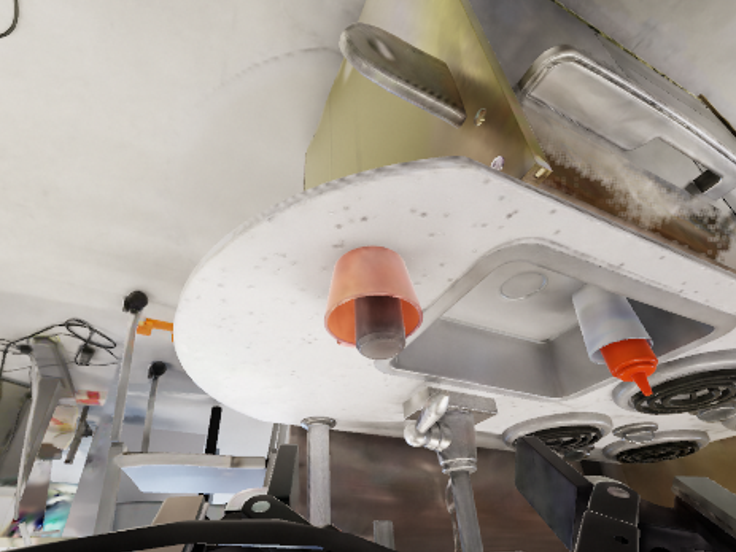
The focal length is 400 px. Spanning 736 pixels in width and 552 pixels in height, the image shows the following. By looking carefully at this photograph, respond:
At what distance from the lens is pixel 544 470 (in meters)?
0.13

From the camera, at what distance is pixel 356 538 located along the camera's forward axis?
0.191ft

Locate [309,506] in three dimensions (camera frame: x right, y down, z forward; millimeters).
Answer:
(-67, 253, 391)

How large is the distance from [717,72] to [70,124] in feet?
3.78

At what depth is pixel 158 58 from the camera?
2.238 ft

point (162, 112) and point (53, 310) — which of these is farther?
point (53, 310)

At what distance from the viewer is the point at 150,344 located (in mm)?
1338

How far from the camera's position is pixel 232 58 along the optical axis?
694mm

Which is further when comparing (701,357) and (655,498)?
(655,498)

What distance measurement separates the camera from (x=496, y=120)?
25.9 centimetres

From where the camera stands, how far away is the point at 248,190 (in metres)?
0.89

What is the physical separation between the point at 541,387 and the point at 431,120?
0.30 m

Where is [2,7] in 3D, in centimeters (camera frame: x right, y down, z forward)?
(-54.7, -38.5, 61.2)

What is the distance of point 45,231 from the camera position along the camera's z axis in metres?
0.93

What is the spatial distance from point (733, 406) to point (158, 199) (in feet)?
3.37

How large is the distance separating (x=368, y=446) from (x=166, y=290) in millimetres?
880

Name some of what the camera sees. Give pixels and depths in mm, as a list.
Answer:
- faucet (468, 513): 349 mm
- tap lever (441, 400): 357 mm
- orange container (363, 271): 219 mm

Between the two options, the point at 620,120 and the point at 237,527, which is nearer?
the point at 237,527
